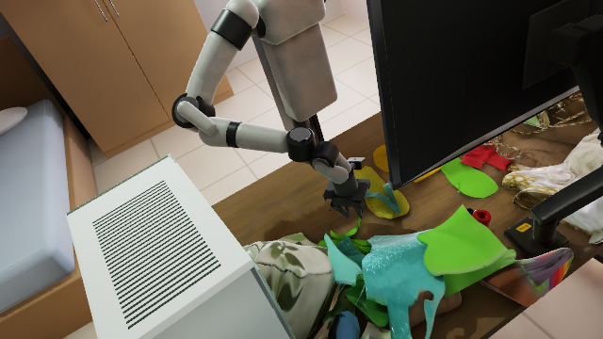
How far does the camera sit from the green sole @ column 456, row 173? (Unit: cm) A rough figure will do.
=> 113 centimeters, roughly.
Say the depth of the folded green sheet @ column 448, row 250. (Unit: cm) A rough figure will do.
=> About 86 centimeters.
ok so the rainbow striped pouch @ column 542, row 276 and point column 548, row 141, which one is further away from the camera in this shot
=> Point column 548, row 141 is further.
From where this photo was taken, how far away is point column 144, row 182? (Unit: cm) A rough figure will do.
=> It's 73 centimeters away.
Given the large teal glitter sheet @ column 385, row 273 and point column 317, row 94, return the one closer to the camera.
=> The large teal glitter sheet @ column 385, row 273, I think.
Estimate the distance between the camera and point column 518, row 337. (Unit: cm) A rough figure will do.
=> That's 149 centimeters.
If I'm looking through this camera, how far away is point column 224, row 296? (Unit: cm) A rough figure will do.
=> Depth: 54 centimeters.
Tell me if point column 349, row 244 is nearer to the camera than 50 centimeters. True or false?
=> false
